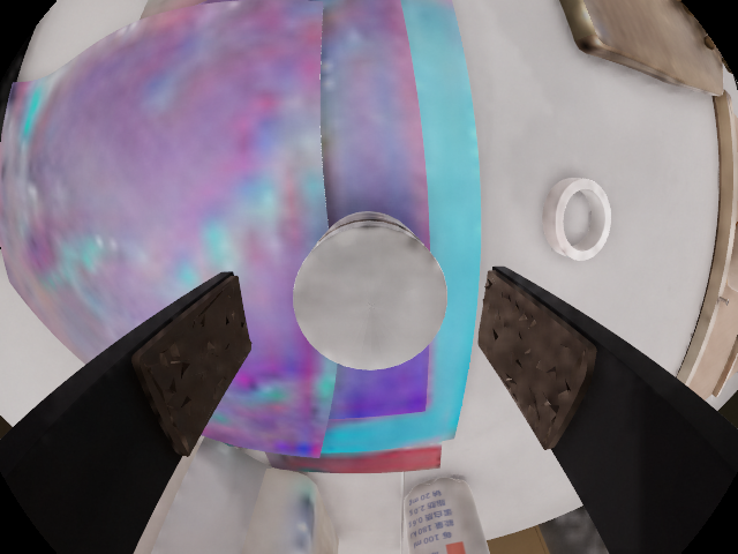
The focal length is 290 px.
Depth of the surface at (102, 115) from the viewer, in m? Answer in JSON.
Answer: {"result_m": 0.103}
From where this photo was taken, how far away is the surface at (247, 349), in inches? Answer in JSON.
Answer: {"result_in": 3.1}
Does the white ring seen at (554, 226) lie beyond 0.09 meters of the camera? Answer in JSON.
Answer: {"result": true}
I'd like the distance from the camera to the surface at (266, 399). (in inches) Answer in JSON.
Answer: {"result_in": 6.3}
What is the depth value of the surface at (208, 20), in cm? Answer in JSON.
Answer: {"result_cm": 9.3}
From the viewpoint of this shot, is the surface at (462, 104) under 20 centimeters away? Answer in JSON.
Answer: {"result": true}
